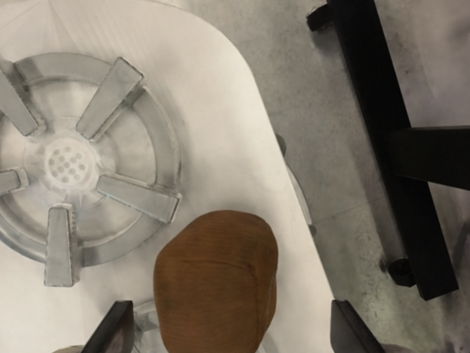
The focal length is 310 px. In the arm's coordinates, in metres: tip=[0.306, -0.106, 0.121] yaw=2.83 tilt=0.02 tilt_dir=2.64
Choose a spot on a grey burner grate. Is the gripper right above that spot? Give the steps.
Grey burner grate: pixel (37, 172)
Spot straight below the gripper: (228, 254)
Gap right in the image ≈ -0.115 m
Gap up in the image ≈ 0.057 m
Image right, in the arm's axes = (cos(yaw), sin(yaw)) = (cos(2.83), sin(2.83)) = (-0.952, 0.307)
Image up, in the arm's axes = (-sin(yaw), cos(yaw)) = (-0.307, -0.952)
Move = gap right * image right + gap up * image up = -0.115 * (-0.952, 0.307) + 0.057 * (-0.307, -0.952) = (0.092, -0.090) m
New position = tip + move = (0.306, -0.106) + (0.092, -0.090) = (0.398, -0.196) m
Distance to move = sqrt(0.092^2 + (-0.090)^2) = 0.129 m
Lined up (within 0.02 m)? 0.129 >= 0.02, so no
